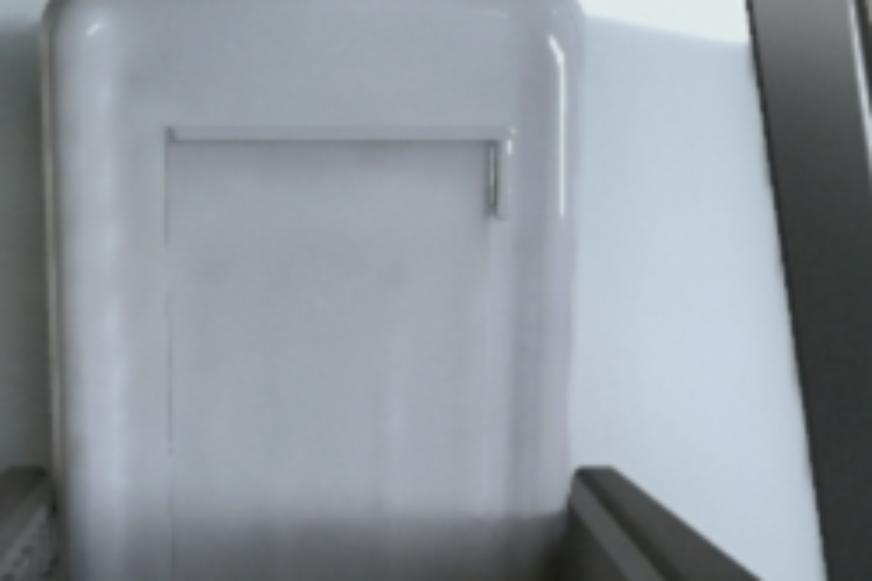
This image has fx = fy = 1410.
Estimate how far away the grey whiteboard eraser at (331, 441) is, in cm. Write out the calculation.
True span ≈ 4.9 cm
Endpoints: (52, 441), (574, 441)
Apparent span = 574 - 52 = 522 px
Distance = focal length * true span / apparent span = 1410 * 4.9 / 522 = 13.2 cm
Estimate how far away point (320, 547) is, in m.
0.135
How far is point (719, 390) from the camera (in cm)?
17.8
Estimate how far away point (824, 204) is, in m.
0.173
